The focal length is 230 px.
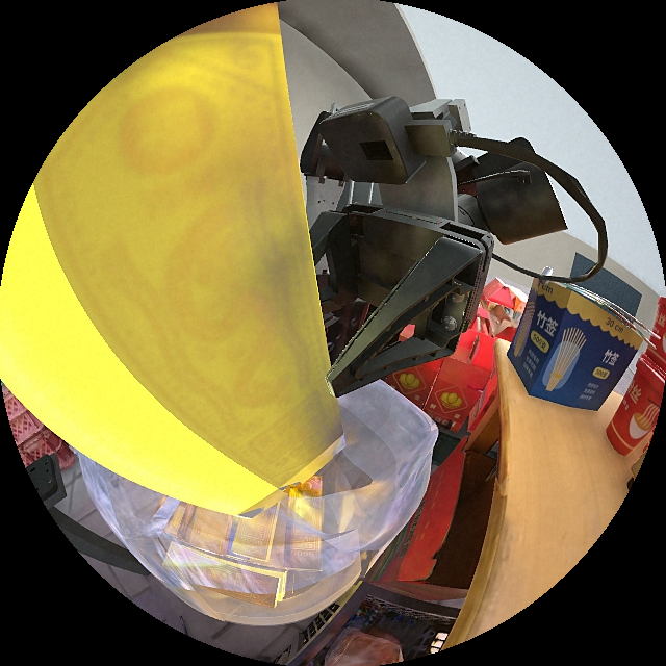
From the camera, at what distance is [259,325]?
0.064 m

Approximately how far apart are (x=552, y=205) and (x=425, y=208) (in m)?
0.089

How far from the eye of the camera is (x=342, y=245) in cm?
13.7

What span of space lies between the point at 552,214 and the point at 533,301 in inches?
8.75

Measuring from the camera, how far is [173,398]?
0.052 metres

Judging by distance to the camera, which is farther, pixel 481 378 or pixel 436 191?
pixel 481 378

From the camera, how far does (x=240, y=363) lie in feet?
0.213

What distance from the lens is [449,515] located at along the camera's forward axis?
0.239 m

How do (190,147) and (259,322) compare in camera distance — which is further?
(259,322)

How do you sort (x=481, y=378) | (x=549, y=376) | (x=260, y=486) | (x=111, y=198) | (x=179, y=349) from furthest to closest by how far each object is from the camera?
(x=481, y=378) → (x=549, y=376) → (x=260, y=486) → (x=179, y=349) → (x=111, y=198)

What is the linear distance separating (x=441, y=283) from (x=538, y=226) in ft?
0.372

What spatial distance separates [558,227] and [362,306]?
2.364 ft

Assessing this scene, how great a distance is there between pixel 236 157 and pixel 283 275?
34 mm

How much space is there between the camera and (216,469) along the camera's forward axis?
7.7cm

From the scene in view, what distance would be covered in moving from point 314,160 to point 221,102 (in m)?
0.371

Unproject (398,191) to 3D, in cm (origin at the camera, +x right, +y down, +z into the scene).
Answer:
(4.0, -8.8, 12.2)

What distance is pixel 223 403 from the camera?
66 millimetres

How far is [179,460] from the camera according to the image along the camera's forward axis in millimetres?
62

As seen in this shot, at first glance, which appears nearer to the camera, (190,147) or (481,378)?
(190,147)

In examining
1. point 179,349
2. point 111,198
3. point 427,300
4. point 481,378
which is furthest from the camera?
point 481,378

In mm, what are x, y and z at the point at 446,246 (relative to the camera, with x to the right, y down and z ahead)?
(48, -37, 85)

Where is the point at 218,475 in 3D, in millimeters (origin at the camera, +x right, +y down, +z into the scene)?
(-50, 62, 79)

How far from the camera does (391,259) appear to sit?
0.133 metres
